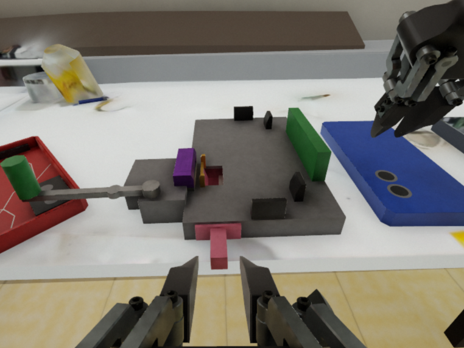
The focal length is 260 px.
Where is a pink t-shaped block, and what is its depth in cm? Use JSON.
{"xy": [205, 233], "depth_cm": 20.4}
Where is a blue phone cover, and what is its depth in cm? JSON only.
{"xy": [394, 194], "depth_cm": 22.8}
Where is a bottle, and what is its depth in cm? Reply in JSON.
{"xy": [71, 74], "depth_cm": 45.9}
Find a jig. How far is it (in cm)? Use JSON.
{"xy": [273, 158], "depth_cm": 27.5}
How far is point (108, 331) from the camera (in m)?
0.075
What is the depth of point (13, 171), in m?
0.195
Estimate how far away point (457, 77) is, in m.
0.170
